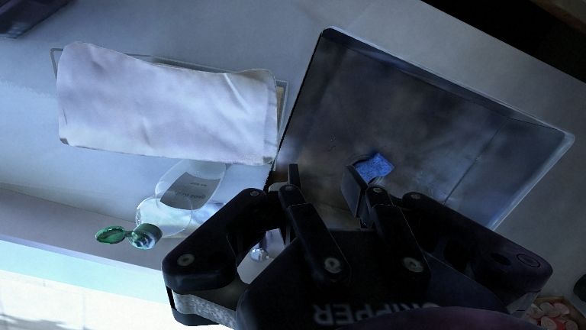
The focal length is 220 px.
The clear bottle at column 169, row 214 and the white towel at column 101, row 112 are 0.135 m apart.
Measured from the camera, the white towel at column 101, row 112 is 0.242 m away.
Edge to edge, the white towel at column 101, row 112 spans 0.104 m.
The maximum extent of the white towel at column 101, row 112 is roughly 0.231 m.
